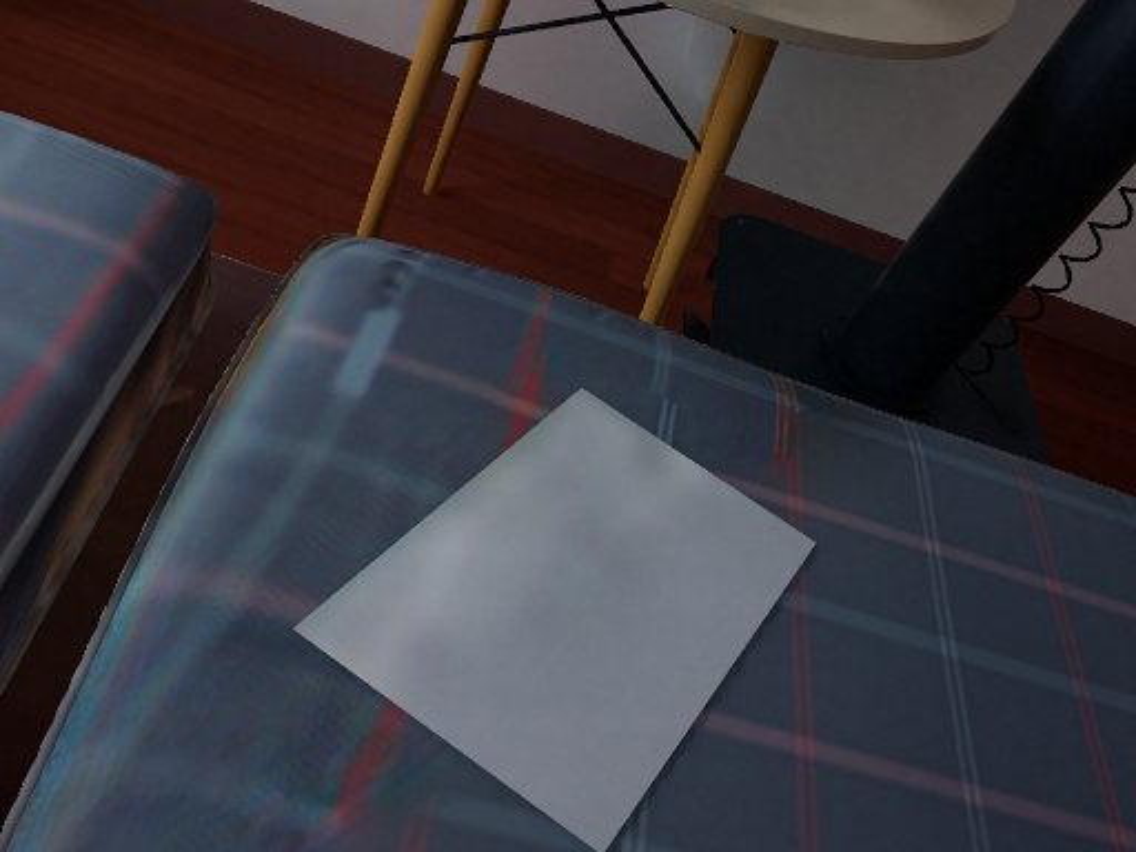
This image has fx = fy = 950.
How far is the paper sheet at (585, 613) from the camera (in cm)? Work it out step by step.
True span ≈ 20.9 cm
Edge pixels: (434, 510), (709, 698)
Span in the image = √((709 − 434)² + (698 − 510)²) = 333 px
Depth = focal length × true span / span in the image = 950 × 20.9 / 333 = 59.6 cm
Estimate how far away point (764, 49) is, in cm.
101.5
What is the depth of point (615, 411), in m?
0.722
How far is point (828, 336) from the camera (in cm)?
137.4
